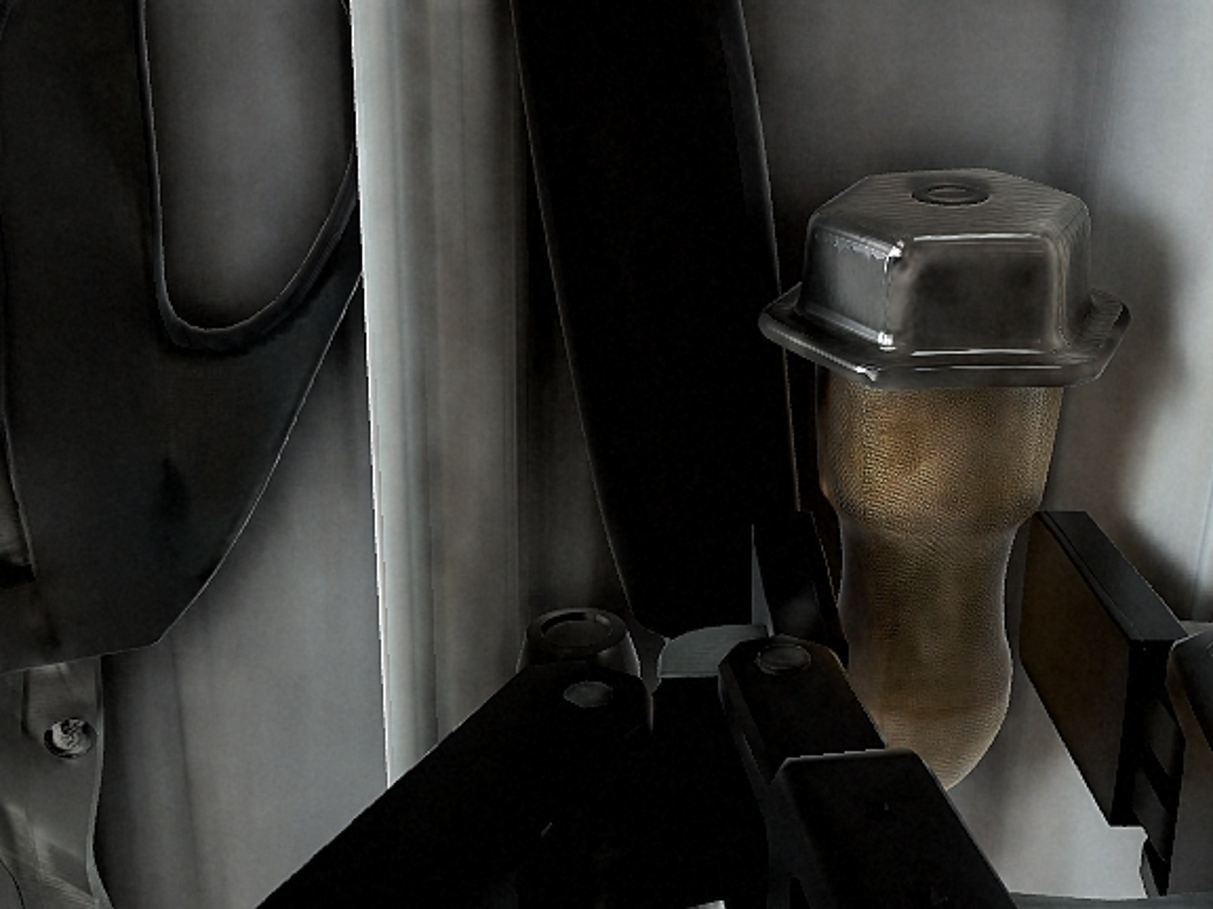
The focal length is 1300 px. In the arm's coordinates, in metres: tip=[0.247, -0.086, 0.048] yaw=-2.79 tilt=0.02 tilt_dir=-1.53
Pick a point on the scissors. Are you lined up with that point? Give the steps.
Scissors: at (93, 487)
Going straight down, the gripper lands at: (892, 526)
Offset right in the image ≈ -0.107 m
Offset up in the image ≈ 0.013 m
Image right, in the arm's axes = (cos(yaw), sin(yaw)) = (cos(-2.79), sin(-2.79)) = (-0.939, -0.344)
Image up, in the arm's axes = (-sin(yaw), cos(yaw)) = (0.344, -0.939)
Move = offset right × image right + offset up × image up = -0.107 × (-0.939, -0.344) + 0.013 × (0.344, -0.939) = (0.105, 0.025) m
Goal = tip + move = (0.247, -0.086) + (0.105, 0.025) = (0.352, -0.061) m
Length of the move = √(0.105² + 0.025²) = 0.108 m
Lined up (within 0.02 m)? 0.108 ≥ 0.02, so no
